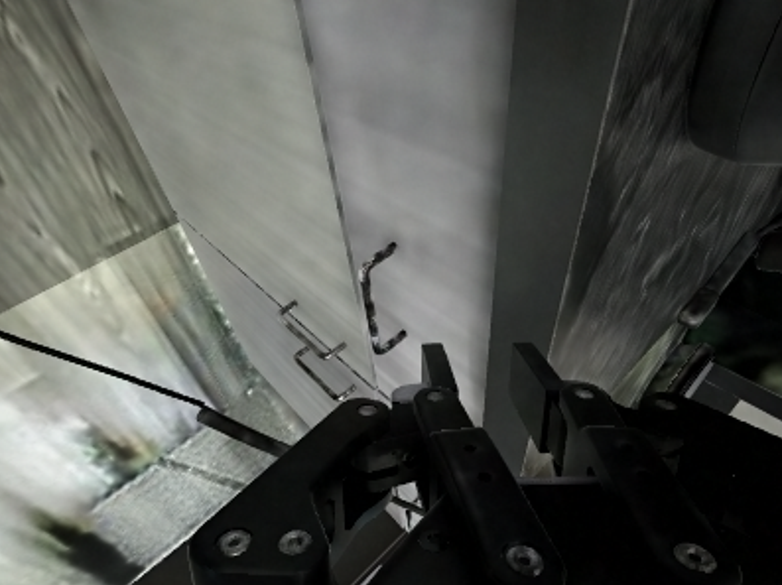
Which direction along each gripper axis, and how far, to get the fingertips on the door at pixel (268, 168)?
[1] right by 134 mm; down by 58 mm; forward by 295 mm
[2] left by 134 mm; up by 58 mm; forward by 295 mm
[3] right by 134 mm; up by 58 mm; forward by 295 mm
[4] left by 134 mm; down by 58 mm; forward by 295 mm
2

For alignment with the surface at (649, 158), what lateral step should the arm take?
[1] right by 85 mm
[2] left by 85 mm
1

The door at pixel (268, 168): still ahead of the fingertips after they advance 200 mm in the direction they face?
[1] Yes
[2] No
1

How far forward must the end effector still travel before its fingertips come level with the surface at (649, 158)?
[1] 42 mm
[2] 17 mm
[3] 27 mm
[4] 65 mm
4

